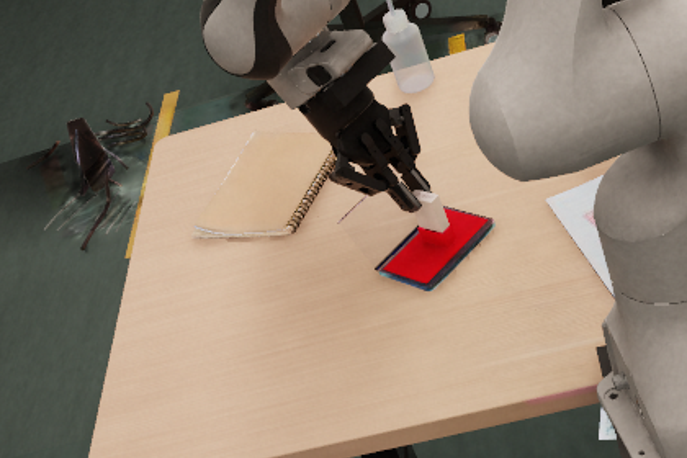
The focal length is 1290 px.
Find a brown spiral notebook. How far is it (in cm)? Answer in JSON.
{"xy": [249, 210], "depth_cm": 166.8}
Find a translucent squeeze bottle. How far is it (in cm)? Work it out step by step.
Pixel: (409, 67)
Endpoints: (399, 31), (419, 91)
Size in the image = √((419 − 399)² + (91 − 31)²) = 63 px
Physical size ≈ 9.0 cm
Distance from the camera = focal length × physical size ÷ size in the image = 1290 × 9.0 ÷ 63 = 184.3 cm
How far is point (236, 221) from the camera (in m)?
1.657
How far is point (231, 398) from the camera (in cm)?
141.1
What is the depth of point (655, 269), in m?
1.053
